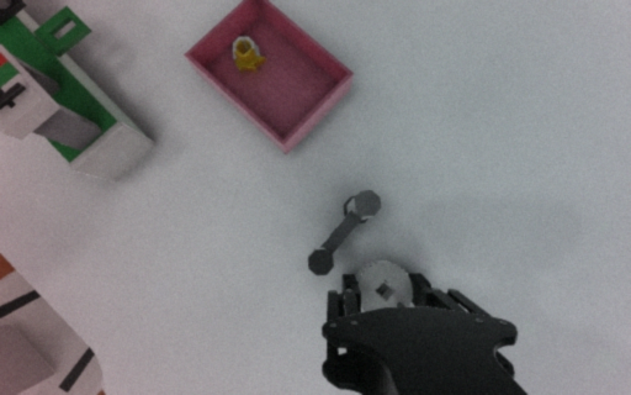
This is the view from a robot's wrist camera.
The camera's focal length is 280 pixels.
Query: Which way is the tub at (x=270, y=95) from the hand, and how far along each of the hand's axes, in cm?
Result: 8.3 to the left, then 14.0 up, then 3.8 forward
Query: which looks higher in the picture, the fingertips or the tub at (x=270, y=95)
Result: the tub at (x=270, y=95)
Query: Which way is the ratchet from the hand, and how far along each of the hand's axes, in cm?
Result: 9.8 to the left, then 16.6 up, then 3.9 forward
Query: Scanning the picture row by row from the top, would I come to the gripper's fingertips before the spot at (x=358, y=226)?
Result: no
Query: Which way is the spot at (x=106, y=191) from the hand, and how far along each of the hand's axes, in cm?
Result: 20.7 to the left, then 6.6 up, then 2.4 forward
